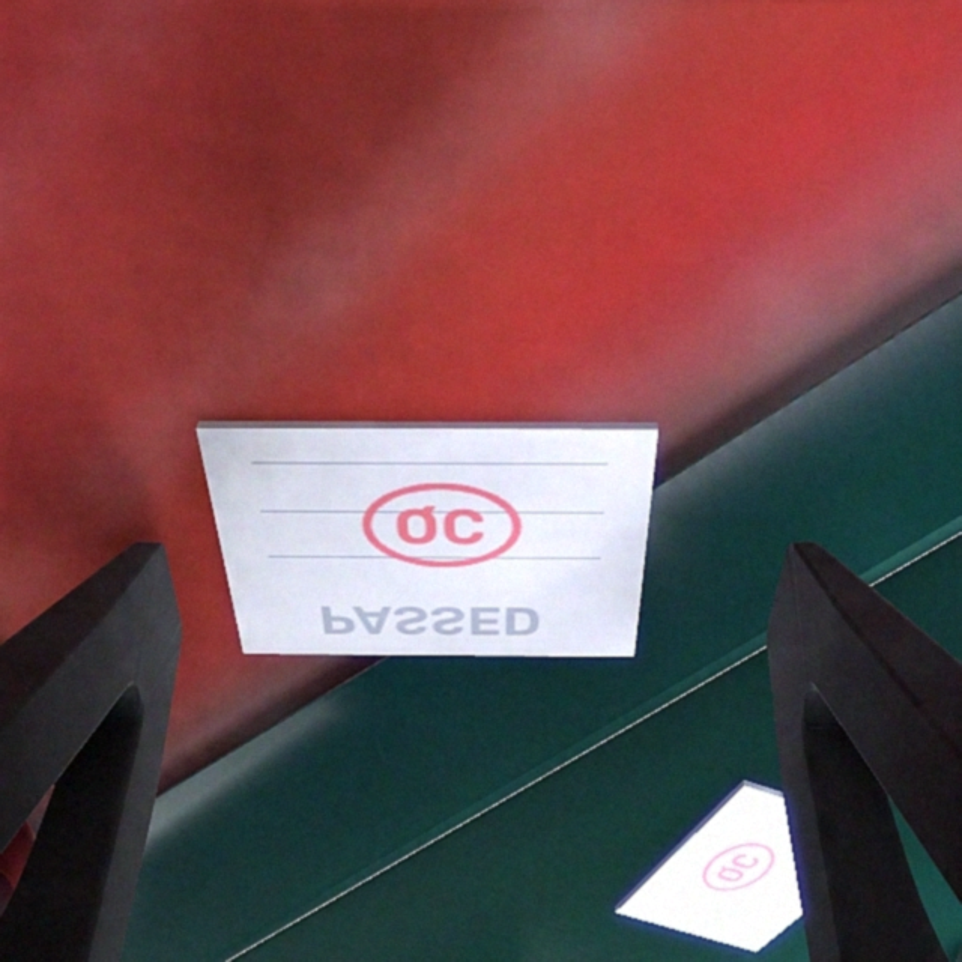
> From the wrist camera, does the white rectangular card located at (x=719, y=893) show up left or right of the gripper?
right
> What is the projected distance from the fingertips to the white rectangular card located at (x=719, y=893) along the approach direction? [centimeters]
approx. 3.4 centimetres
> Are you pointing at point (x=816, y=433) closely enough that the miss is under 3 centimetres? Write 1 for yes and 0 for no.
0
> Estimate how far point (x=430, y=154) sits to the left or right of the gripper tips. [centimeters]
left: 0.3 centimetres
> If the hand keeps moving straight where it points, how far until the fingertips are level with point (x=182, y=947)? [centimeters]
approx. 3.5 centimetres
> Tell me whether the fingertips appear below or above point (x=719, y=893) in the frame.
above
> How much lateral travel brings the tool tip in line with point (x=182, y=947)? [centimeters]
left: 6.3 centimetres
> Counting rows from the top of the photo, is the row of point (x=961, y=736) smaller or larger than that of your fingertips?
larger
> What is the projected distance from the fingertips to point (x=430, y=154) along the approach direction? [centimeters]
approx. 0.6 centimetres
